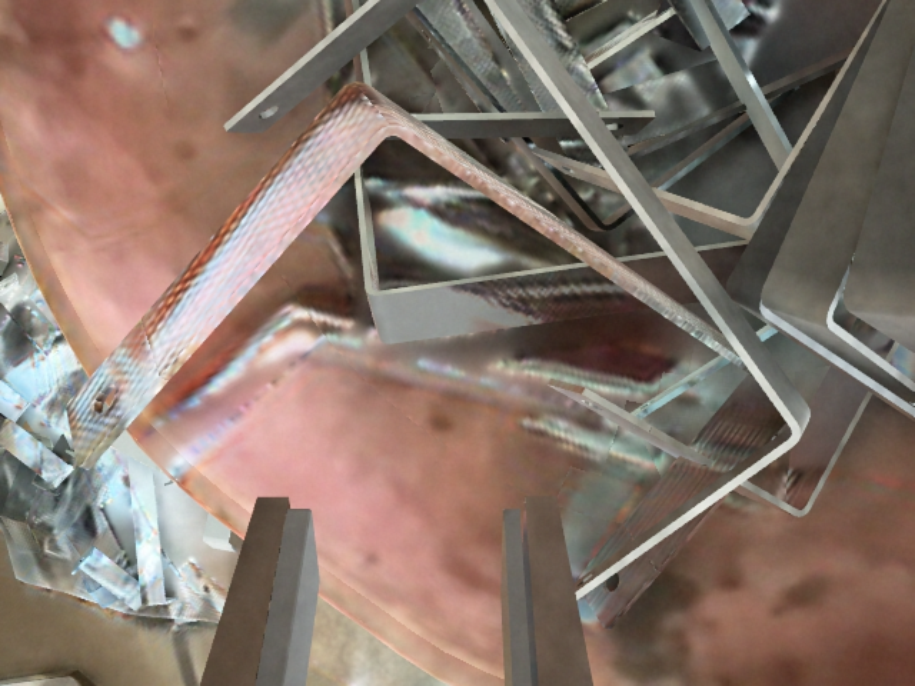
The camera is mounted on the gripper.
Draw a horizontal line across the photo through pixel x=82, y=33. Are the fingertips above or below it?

below

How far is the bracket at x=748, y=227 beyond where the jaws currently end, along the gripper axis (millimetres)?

around 123 millimetres

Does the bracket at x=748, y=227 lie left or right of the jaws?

right

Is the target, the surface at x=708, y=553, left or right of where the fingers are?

right

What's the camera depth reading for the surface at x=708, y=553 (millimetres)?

around 283 millimetres

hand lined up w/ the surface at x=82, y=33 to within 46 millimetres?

no

